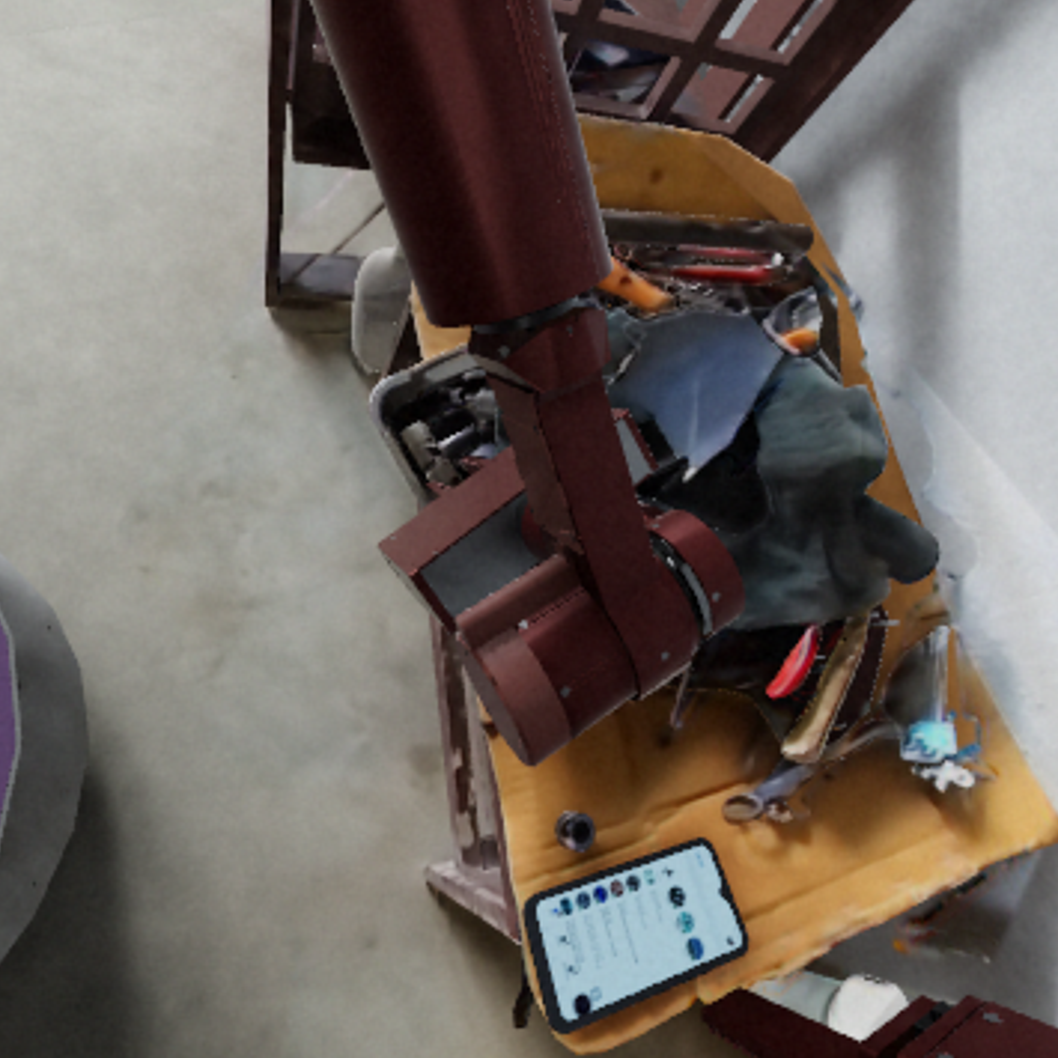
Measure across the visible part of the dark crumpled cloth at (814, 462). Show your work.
Actual span ≈ 25.2 cm
Edge pixels: (803, 358), (833, 622)
Span in the image = √((833 - 803)² + (622 - 358)²) = 266 px
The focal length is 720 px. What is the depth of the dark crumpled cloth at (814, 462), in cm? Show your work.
Depth = focal length · actual span / span in the image = 720 · 25.2 / 266 = 68.2 cm
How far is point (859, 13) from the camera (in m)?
0.772
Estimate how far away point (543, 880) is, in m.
0.513
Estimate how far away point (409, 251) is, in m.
0.199
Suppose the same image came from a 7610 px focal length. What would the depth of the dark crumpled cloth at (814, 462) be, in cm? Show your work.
Depth = focal length · actual span / span in the image = 7610 · 25.2 / 266 = 720.9 cm
